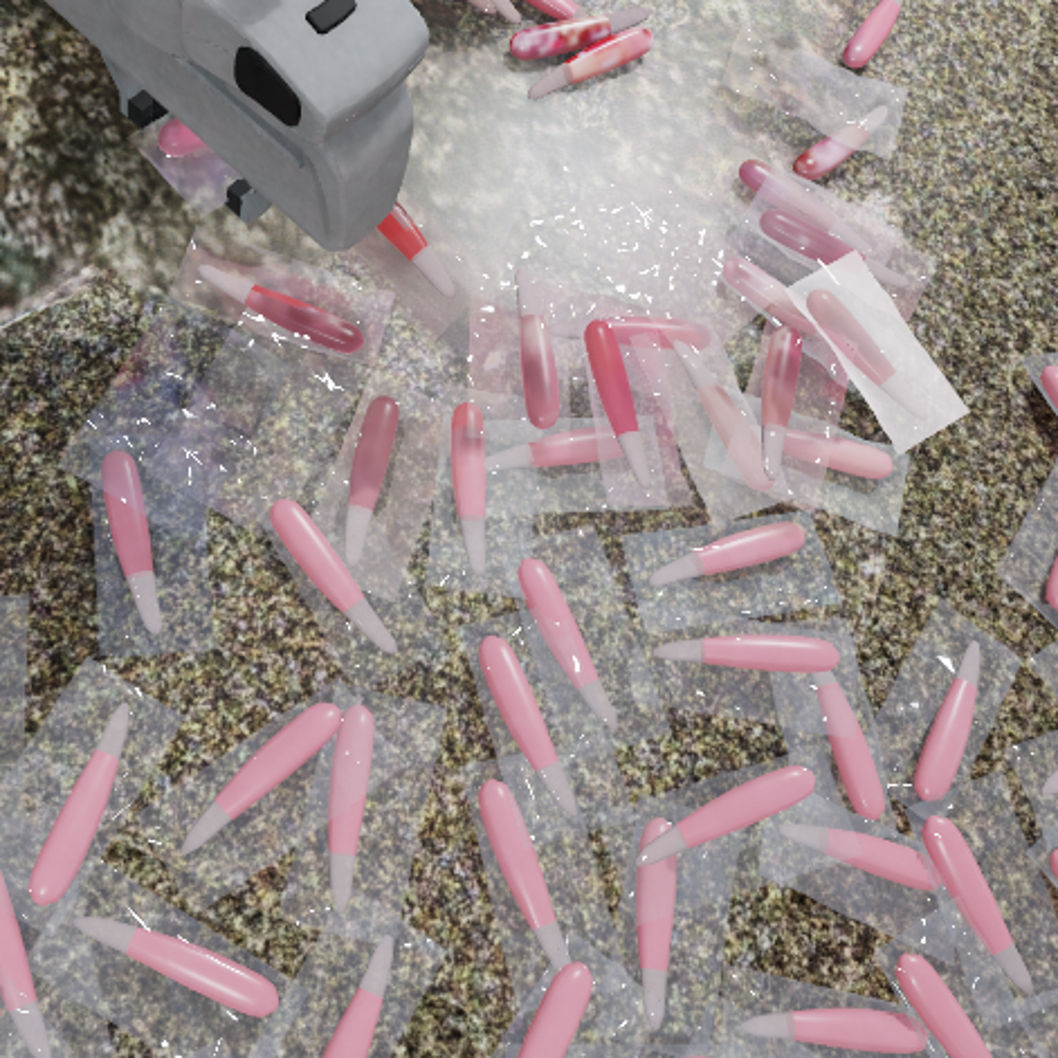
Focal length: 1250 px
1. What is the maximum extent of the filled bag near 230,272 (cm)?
11.7
